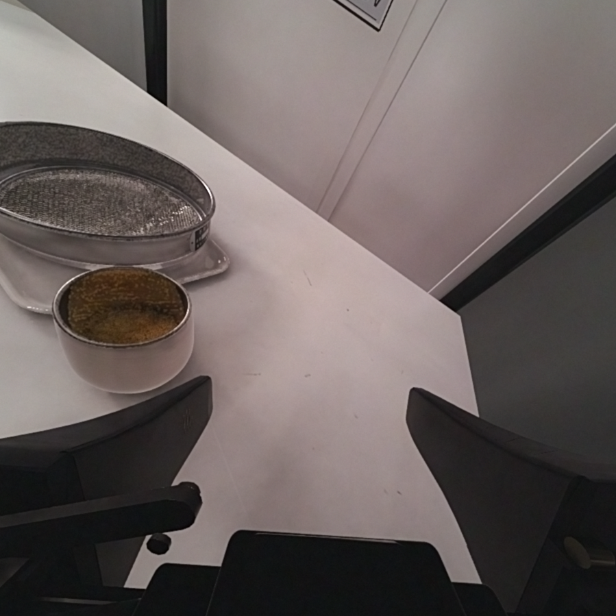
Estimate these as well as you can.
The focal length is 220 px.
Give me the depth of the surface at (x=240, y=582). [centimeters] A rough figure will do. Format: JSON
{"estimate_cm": 2}
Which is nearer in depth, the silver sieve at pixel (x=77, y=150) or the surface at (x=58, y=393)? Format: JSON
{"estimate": "surface at (x=58, y=393)"}
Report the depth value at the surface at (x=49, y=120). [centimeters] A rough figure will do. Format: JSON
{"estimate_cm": 37}
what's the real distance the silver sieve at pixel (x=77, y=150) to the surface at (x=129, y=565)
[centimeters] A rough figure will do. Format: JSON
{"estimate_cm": 42}
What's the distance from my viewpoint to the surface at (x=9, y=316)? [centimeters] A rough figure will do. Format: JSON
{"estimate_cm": 17}
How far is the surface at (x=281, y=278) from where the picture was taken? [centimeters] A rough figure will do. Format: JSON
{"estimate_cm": 35}
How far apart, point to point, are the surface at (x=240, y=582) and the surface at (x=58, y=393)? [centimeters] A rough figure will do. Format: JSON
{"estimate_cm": 22}
